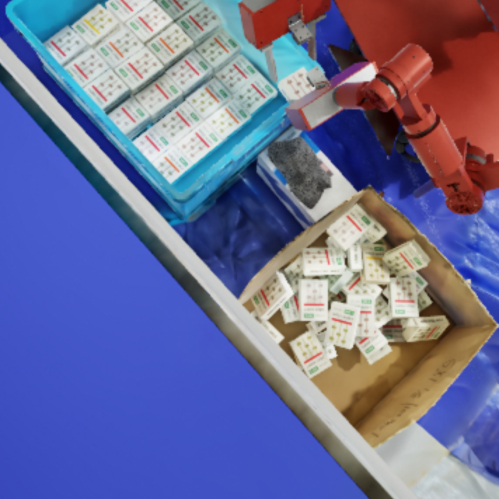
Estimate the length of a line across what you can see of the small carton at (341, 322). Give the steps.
Physical size ≈ 9.6 cm
Edges: (337, 346), (346, 304)
Size in pixels = √((346 − 337)² + (346 − 304)²) = 43 px
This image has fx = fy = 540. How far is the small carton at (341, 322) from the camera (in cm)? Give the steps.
Depth = focal length × physical size ÷ size in pixels = 540 × 9.6 ÷ 43 = 120.6 cm
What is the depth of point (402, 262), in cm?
123.7
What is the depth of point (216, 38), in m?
1.36
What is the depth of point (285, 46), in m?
1.22
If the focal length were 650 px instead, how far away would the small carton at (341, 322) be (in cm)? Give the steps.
Depth = focal length × physical size ÷ size in pixels = 650 × 9.6 ÷ 43 = 145.1 cm
